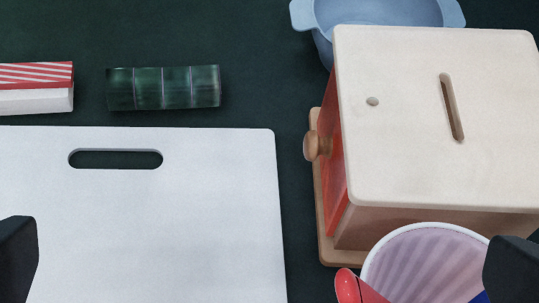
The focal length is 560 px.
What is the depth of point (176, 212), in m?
0.46
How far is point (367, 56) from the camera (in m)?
0.41
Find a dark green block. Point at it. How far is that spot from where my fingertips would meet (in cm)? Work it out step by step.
Where the fingertips would meet: pixel (259, 251), depth: about 11.0 cm
Dark green block: pixel (188, 81), depth: about 49.5 cm
Ahead = object depth - fingertip depth = 49.5 - 11.0 = 38.5 cm
Right of the fingertips: about -2.4 cm
Down from the fingertips: about -8.8 cm
Straight-line distance = sqrt(ahead^2 + right^2 + down^2) = sqrt(38.5^2 + (-2.4)^2 + (-8.8)^2) = 39.6 cm
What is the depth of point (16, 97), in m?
0.50
